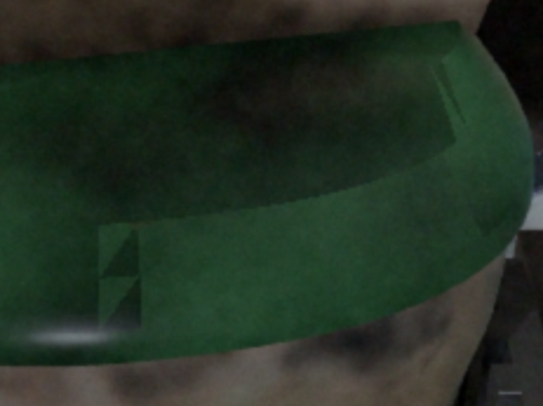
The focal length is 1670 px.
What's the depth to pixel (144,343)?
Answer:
2.6 inches
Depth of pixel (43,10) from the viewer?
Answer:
2.6 inches
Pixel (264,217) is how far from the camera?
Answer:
2.6 inches
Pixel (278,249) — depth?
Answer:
2.6 inches
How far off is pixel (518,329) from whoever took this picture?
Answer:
3.4 inches
